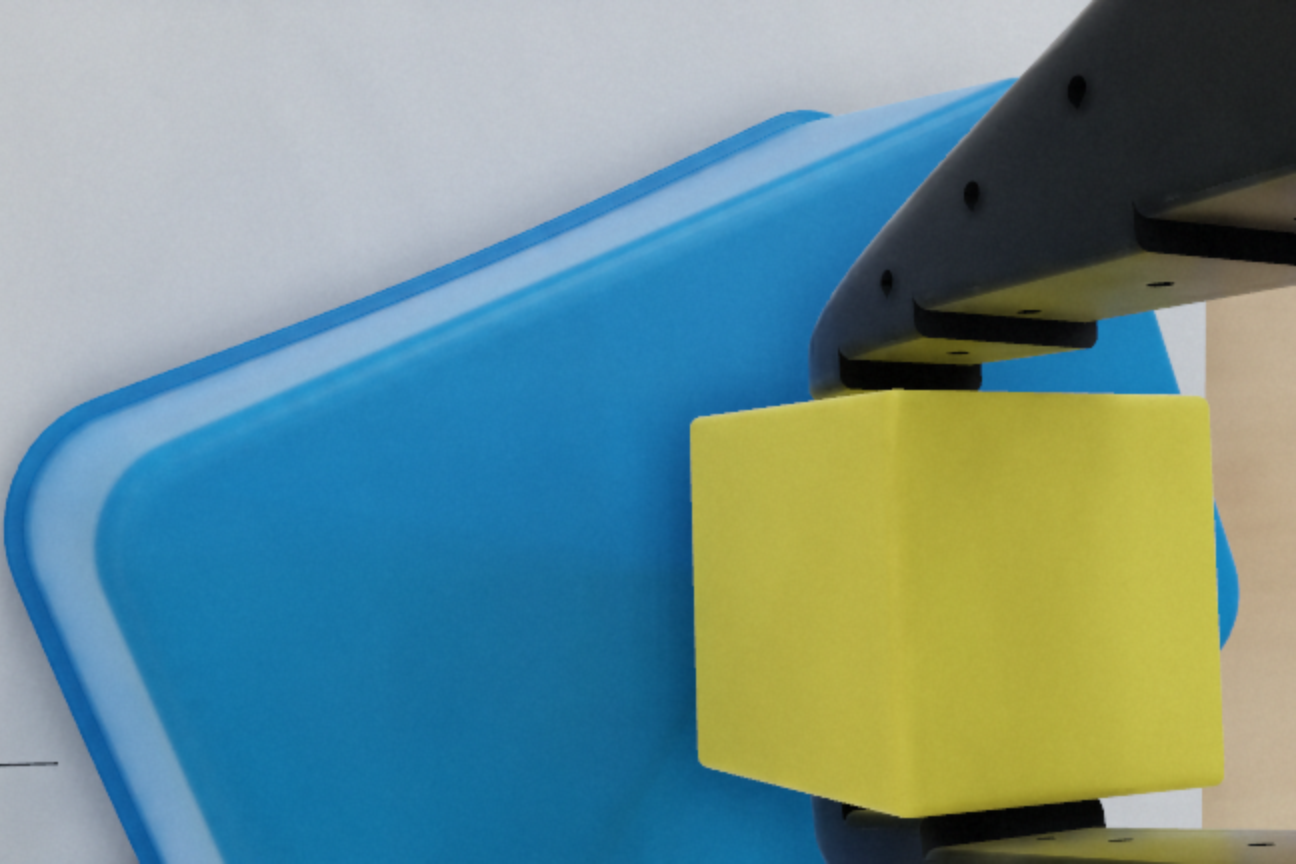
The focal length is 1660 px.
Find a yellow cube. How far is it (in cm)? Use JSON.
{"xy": [1031, 613], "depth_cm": 9.9}
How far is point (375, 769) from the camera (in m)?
0.12
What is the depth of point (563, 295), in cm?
12.5
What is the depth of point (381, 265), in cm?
15.6
